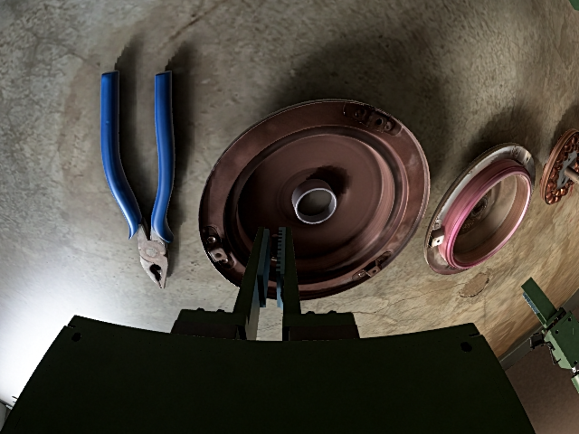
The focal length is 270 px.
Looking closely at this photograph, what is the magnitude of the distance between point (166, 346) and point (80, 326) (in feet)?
0.126

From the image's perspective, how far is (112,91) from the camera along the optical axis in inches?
5.53

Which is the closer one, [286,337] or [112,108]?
[286,337]

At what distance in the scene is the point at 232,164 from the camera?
170mm

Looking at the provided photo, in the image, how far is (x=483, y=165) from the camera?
0.222m

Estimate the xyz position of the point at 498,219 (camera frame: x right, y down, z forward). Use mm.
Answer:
(295, 3, 302)

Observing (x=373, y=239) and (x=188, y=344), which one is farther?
(x=373, y=239)

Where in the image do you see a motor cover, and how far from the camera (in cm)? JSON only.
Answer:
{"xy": [488, 194], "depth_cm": 28.8}

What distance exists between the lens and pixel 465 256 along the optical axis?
0.304 metres

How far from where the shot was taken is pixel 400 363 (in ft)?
0.220

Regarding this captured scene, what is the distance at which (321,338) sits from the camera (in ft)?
0.265

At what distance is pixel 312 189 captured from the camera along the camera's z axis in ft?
0.715

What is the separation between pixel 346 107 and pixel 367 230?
138 mm

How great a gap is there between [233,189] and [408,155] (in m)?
0.135

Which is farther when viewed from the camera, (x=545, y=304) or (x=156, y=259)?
(x=545, y=304)

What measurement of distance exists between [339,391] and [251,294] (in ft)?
0.193

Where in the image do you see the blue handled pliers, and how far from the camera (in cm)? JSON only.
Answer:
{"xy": [158, 259], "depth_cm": 23.3}

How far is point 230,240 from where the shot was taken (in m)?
0.215

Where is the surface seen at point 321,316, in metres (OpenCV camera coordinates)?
(0.011, 0.035, 0.090)
